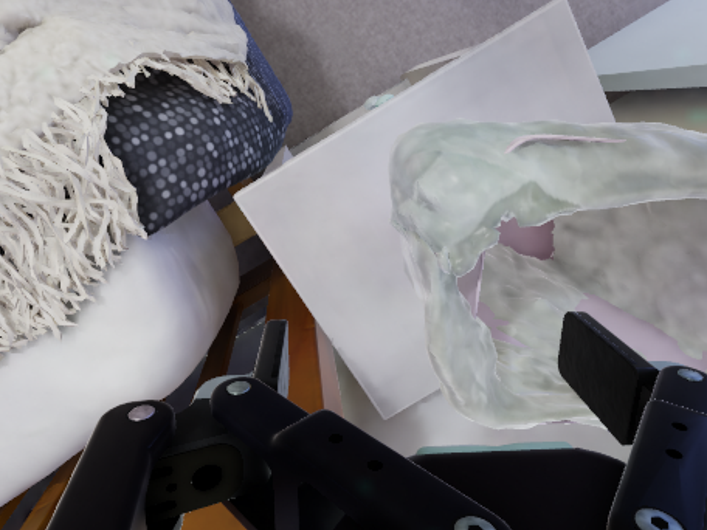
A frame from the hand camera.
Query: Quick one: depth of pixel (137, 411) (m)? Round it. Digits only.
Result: 0.10
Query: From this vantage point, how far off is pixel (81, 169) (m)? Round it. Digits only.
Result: 0.41
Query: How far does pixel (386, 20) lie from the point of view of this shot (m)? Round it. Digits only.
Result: 1.11
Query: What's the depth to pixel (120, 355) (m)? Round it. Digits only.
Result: 0.47
